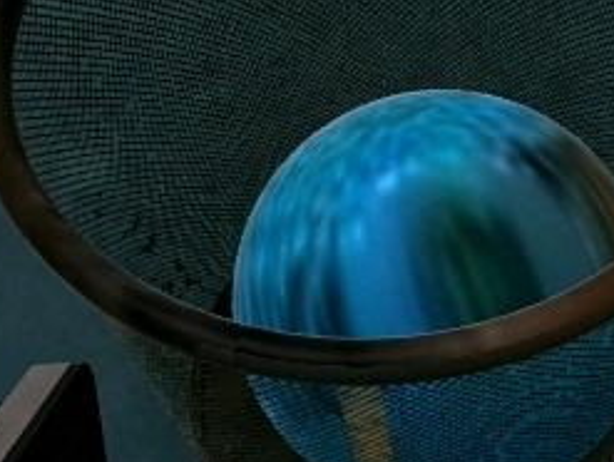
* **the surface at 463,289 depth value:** 14.0 cm
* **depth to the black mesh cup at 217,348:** 10.0 cm
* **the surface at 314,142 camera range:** 16.4 cm
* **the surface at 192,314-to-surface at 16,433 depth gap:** 2.2 cm
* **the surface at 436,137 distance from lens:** 15.1 cm
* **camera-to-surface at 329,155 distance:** 15.7 cm
